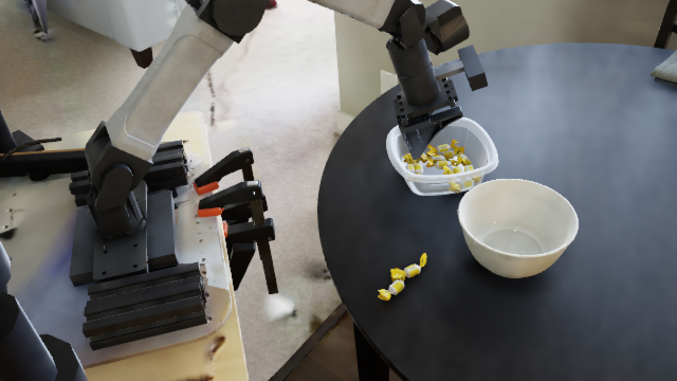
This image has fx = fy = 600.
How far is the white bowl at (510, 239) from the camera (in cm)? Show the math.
Physical size ~ 15.9 cm
Opposite edges: (477, 185), (553, 262)
Size in pixels = sqrt((553 - 477)**2 + (262 - 185)**2) = 108 px
Depth = focal length * physical size / size in pixels = 600 * 15.9 / 108 = 88.3 cm
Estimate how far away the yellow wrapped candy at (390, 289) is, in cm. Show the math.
Physical size ~ 5.2 cm
Opposite edges: (381, 299), (405, 274)
Size in pixels = sqrt((405 - 381)**2 + (299 - 274)**2) = 35 px
Depth = focal length * physical size / size in pixels = 600 * 5.2 / 35 = 89.1 cm
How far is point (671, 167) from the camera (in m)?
1.028
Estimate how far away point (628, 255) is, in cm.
88.1
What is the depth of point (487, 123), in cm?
116.4
